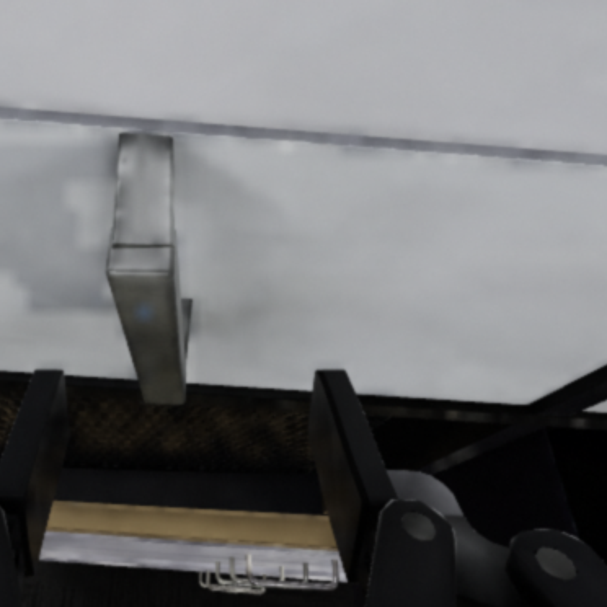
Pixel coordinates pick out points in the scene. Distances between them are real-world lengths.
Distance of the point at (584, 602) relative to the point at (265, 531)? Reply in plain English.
Looks like 22.0 inches.

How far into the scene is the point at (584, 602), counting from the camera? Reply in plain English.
The camera is 4.0 inches from the point at (584, 602).

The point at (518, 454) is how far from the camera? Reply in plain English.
Around 13.6 inches.

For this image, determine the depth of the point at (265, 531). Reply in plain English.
It's about 24.5 inches away.

